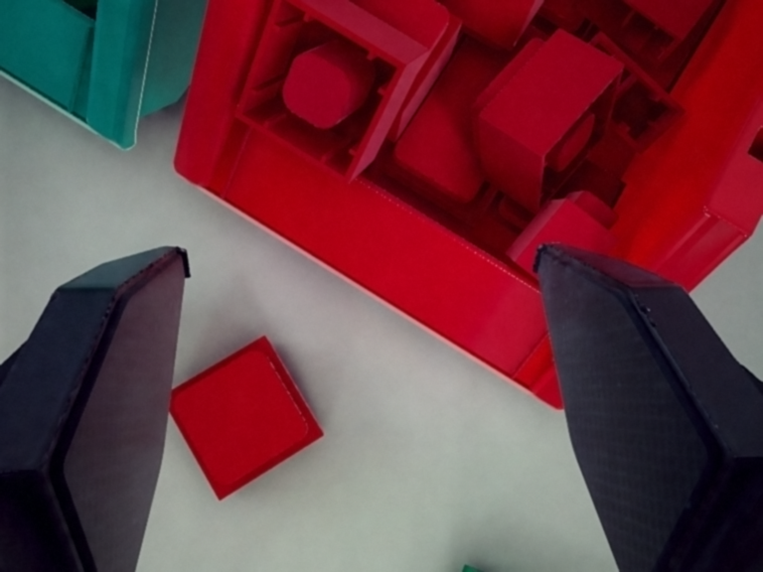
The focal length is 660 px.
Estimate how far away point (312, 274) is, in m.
0.201
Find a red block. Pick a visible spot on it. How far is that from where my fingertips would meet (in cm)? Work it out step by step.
Where the fingertips would meet: at (357, 274), depth ≈ 10.6 cm
Red block: at (263, 420), depth ≈ 16.8 cm
Forward = object depth − fingertip depth = 16.8 − 10.6 = 6.2 cm
Right of the fingertips ≈ -2.6 cm
Down from the fingertips ≈ 3.6 cm
Distance = √(forward² + right² + down²) = √(6.2² + (-2.6)² + 3.6²) = 7.6 cm
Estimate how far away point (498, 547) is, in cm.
19.0
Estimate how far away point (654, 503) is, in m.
0.069
